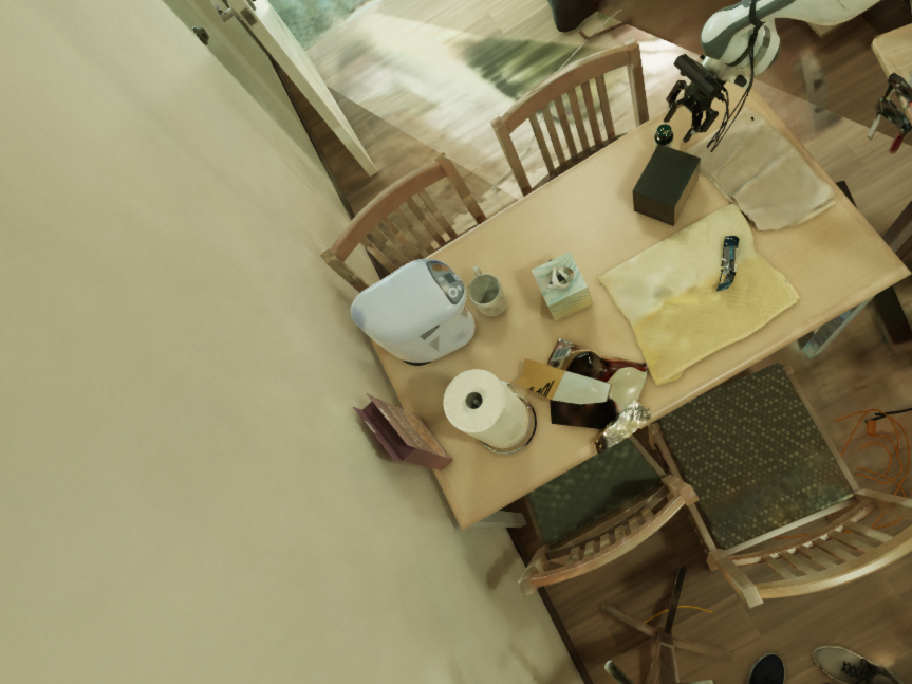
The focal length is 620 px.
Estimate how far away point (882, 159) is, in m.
2.378
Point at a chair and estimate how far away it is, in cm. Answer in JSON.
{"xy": [751, 481], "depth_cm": 180.1}
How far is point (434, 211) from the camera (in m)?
1.950
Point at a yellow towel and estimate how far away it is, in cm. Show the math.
Location: (684, 282)
Edge pixels: (634, 330), (762, 257)
Span in the image = √((762 - 634)² + (330 - 257)²) = 147 px
Real span ≈ 37.7 cm
Distance = focal length × real span / span in the image = 620 × 37.7 / 147 = 159.0 cm
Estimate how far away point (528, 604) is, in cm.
198.8
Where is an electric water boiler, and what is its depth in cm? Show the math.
Location: (412, 333)
Edge pixels: (375, 341), (464, 286)
Span in the image = √((464 - 375)² + (341 - 286)²) = 105 px
Real span ≈ 26.8 cm
Distance = focal length × real span / span in the image = 620 × 26.8 / 105 = 158.2 cm
